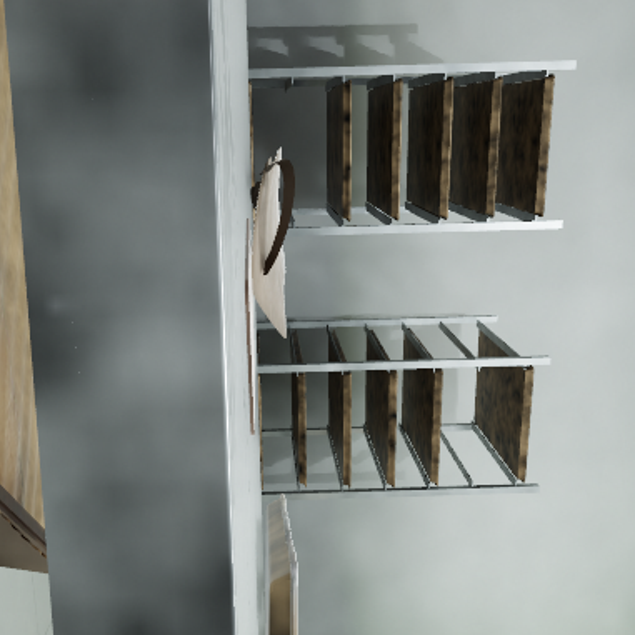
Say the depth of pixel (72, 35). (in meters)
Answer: approximately 0.16 m
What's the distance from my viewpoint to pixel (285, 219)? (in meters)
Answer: approximately 0.69 m
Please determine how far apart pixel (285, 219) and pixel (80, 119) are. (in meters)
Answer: approximately 0.53 m
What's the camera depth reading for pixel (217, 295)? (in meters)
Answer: approximately 0.17 m
